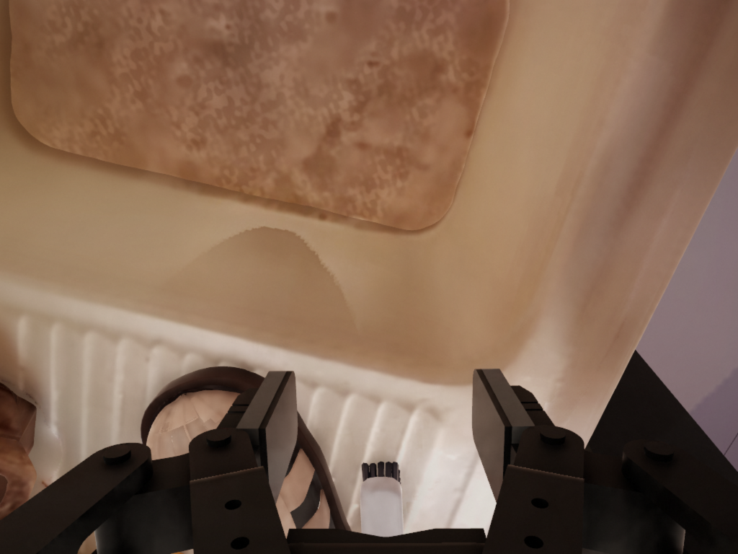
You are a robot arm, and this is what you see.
Input: the depth at the spot at pixel x=56, y=553?
Output: 8.2 cm.
Input: Of the grey scrub brush at x=373, y=488 and the spot at pixel x=375, y=543, which lies nearer to the camera?
Output: The spot at pixel x=375, y=543.
Input: What is the distance between the spot at pixel x=537, y=503 and the spot at pixel x=229, y=509, measured point to point?
Output: 4.7 cm.
Input: Tell me which of the spot at pixel x=523, y=547 and the spot at pixel x=710, y=474 sits nearer to the lens.
Output: The spot at pixel x=523, y=547.
Input: How far is the spot at pixel x=229, y=509 from where the picture was taken?
Output: 8.2 cm.
